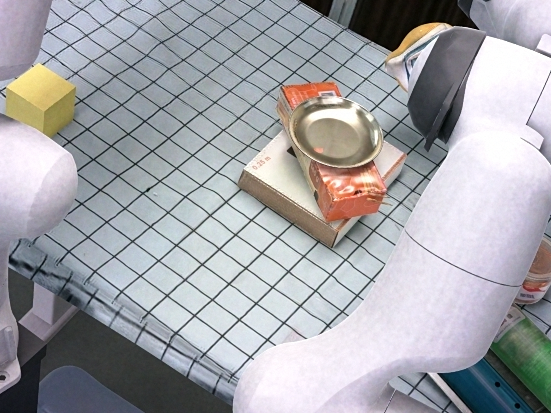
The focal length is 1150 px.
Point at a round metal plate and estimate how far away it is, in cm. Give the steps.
Position in the image: (320, 116)
Endpoints: (289, 116), (382, 147)
Size in the image = sqrt((382 - 289)^2 + (147 - 116)^2) = 98 px
Real size: about 13.8 cm
Depth = focal length * real size / size in the image = 1150 * 13.8 / 98 = 161.9 cm
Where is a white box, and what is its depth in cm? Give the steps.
Position in the image: (276, 171)
Endpoints: (257, 154), (341, 238)
Size in the image = sqrt((341 - 257)^2 + (238 - 154)^2) = 119 px
Real size: about 17.4 cm
Depth = focal length * real size / size in the image = 1150 * 17.4 / 119 = 168.2 cm
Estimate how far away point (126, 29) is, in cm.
184.1
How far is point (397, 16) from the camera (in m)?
2.065
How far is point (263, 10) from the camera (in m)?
1.940
